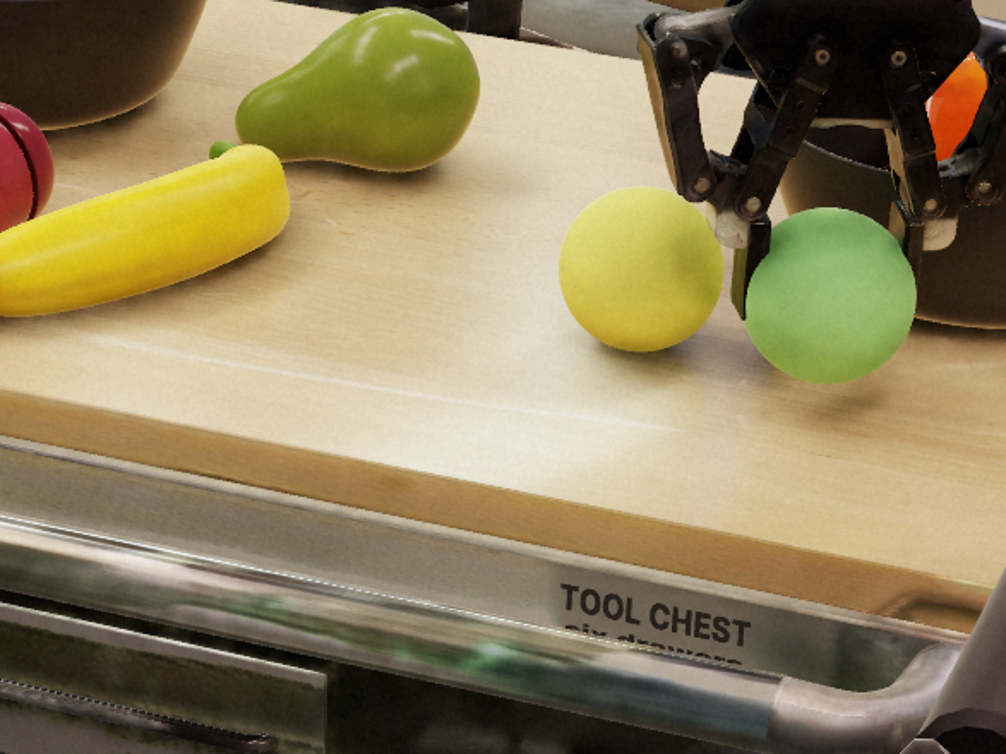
the green toy pear @ (415,71) width estimate	0.06 m
the green ball @ (832,261) est. width	0.06 m
the green toy pear @ (415,71) vs the green ball @ (832,261) closest	the green ball
